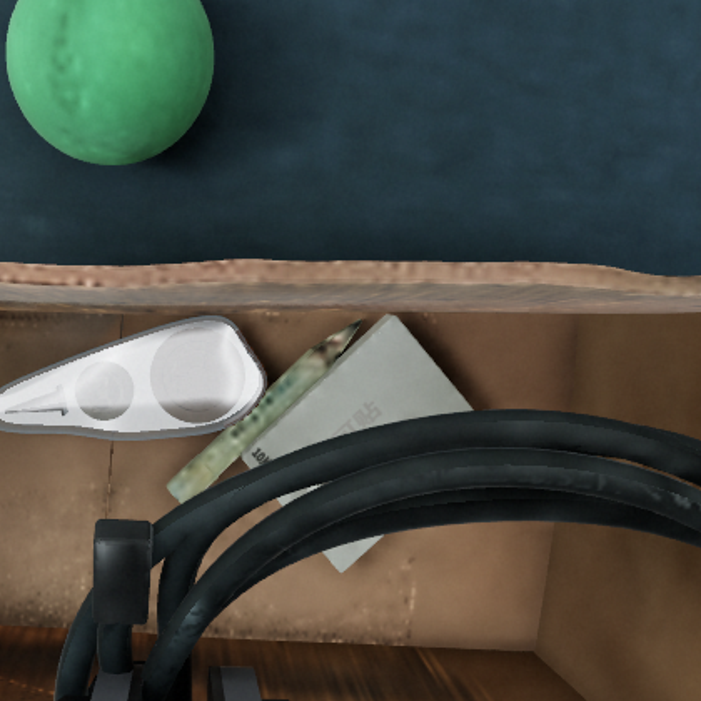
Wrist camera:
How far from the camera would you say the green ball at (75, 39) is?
286 mm
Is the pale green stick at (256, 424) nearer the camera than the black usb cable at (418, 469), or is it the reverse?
the black usb cable
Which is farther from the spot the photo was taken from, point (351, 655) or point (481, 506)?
point (351, 655)
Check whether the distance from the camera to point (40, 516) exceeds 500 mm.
no
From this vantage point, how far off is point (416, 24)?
365 mm
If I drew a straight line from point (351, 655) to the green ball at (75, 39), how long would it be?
218 mm
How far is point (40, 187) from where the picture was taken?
346 mm
